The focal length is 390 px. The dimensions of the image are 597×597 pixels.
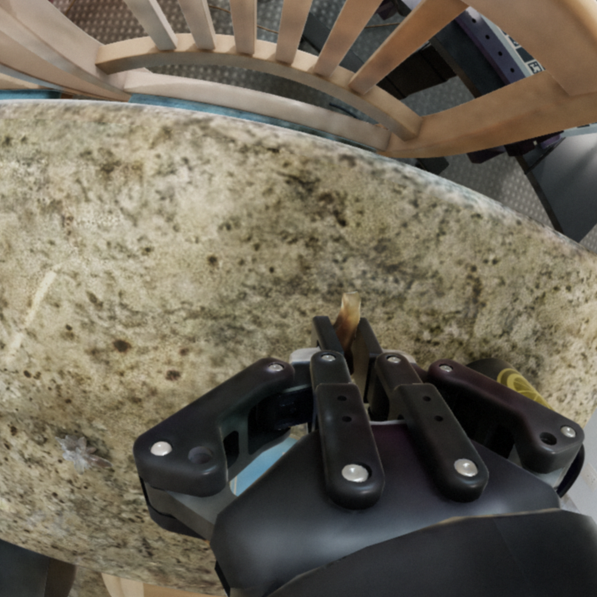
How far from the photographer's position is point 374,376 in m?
0.134

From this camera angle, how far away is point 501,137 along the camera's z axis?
296 millimetres

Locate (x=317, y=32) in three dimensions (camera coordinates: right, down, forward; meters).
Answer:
(0.066, -0.734, 0.903)

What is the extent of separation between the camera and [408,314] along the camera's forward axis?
9.99 inches

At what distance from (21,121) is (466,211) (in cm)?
28.9

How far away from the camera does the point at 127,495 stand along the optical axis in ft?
0.974

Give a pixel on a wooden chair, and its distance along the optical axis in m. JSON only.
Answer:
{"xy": [547, 16], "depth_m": 0.141}

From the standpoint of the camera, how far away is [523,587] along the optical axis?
0.029m

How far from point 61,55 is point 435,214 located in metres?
0.385

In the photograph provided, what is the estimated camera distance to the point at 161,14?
0.296 metres

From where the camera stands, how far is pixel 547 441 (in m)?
0.090

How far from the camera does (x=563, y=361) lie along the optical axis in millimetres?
281

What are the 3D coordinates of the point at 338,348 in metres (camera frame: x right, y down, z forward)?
(0.015, 0.018, 0.139)

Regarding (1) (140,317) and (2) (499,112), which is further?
(2) (499,112)

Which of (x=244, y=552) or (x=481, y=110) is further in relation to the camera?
(x=481, y=110)

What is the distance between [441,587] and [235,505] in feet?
0.165

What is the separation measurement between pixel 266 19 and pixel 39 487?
4.072 feet

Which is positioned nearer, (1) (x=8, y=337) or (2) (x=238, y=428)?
(2) (x=238, y=428)
